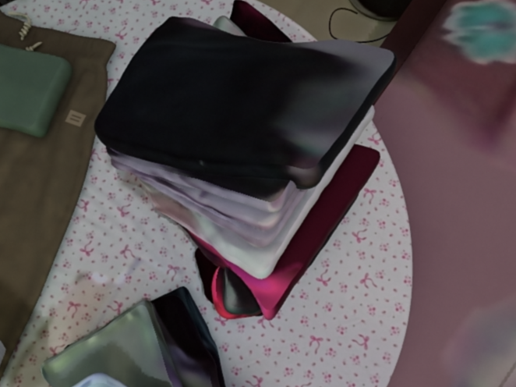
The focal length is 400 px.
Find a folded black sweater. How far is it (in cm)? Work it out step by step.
Pixel: (216, 81)
Endpoints: (118, 81), (362, 120)
Size in the image = √((362 - 118)² + (120 - 81)²) = 247 px
Physical size ≈ 35.3 cm
Depth = focal length × physical size / size in the image = 400 × 35.3 / 247 = 57.2 cm
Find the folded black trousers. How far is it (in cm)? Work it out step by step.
Pixel: (178, 325)
Endpoints: (182, 385), (217, 375)
Size in the image = √((217 - 182)² + (385 - 375)²) = 36 px
Physical size ≈ 5.8 cm
Depth = focal length × physical size / size in the image = 400 × 5.8 / 36 = 64.4 cm
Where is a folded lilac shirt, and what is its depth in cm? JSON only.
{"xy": [245, 212], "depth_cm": 52.4}
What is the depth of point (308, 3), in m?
1.720
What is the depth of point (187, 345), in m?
0.663
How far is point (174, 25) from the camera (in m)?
0.626
